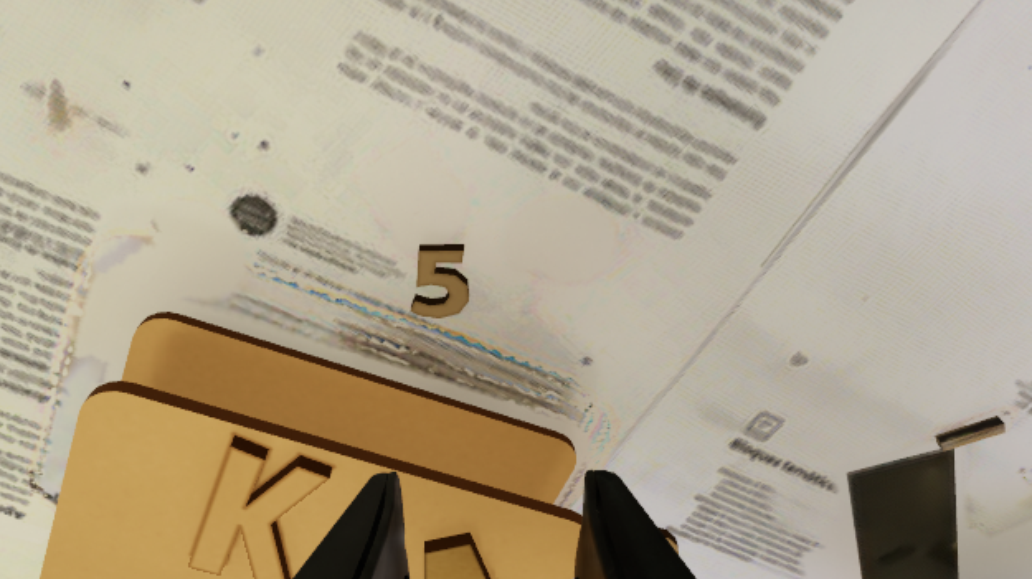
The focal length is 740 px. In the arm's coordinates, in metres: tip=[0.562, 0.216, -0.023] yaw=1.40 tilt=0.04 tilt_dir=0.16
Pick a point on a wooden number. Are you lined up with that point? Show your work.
Wooden number: at (451, 281)
Where the gripper would land: (483, 274)
Offset right in the image ≈ -0.006 m
Offset up in the image ≈ 0.001 m
Image right, in the arm's axes = (cos(yaw), sin(yaw)) = (cos(1.40), sin(1.40)) = (0.170, 0.985)
Image up, in the arm's axes = (-sin(yaw), cos(yaw)) = (-0.985, 0.170)
Move = offset right × image right + offset up × image up = -0.006 × (0.170, 0.985) + 0.001 × (-0.985, 0.170) = (-0.002, -0.006) m
New position = tip + move = (0.562, 0.216) + (-0.002, -0.006) = (0.560, 0.210) m
Distance to move = √((-0.002)² + (-0.006)²) = 0.006 m
Lined up (within 0.02 m)? 0.006 < 0.02, so yes
